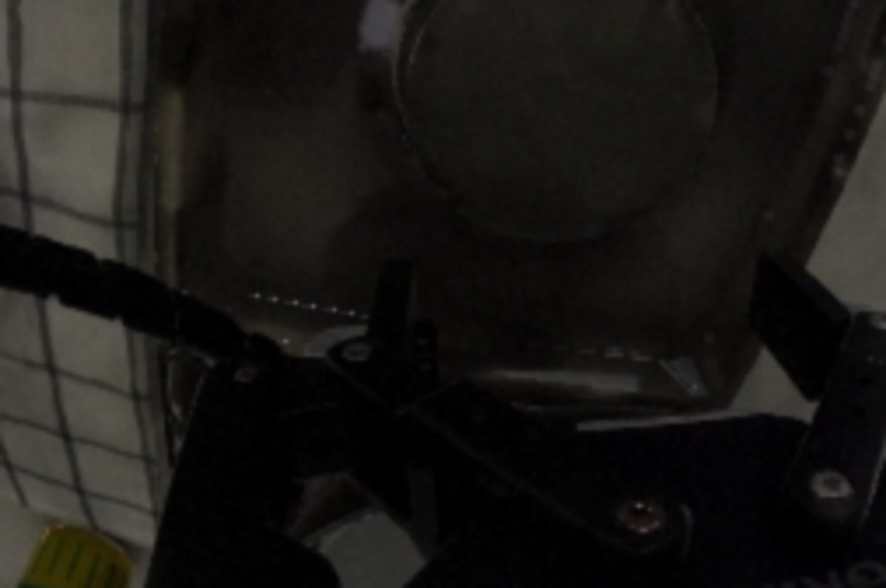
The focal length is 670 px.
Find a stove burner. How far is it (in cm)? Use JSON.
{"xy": [541, 96], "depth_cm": 17.2}
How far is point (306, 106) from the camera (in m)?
0.203
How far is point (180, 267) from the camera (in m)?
0.204
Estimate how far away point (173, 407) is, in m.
0.197
